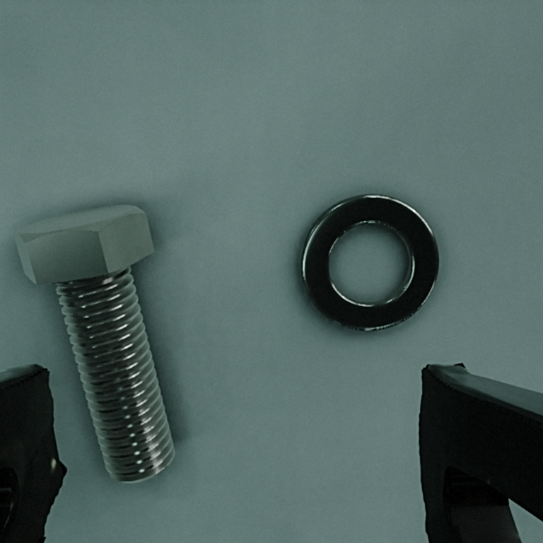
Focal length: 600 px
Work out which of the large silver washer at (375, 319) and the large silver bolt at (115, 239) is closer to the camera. the large silver bolt
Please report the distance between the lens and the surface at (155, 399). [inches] 5.8 inches
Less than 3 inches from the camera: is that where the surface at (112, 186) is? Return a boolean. false
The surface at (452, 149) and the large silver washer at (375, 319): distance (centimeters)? 4.7 centimeters
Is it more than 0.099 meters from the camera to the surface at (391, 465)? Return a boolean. true
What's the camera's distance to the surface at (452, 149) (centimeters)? 15.1 centimeters
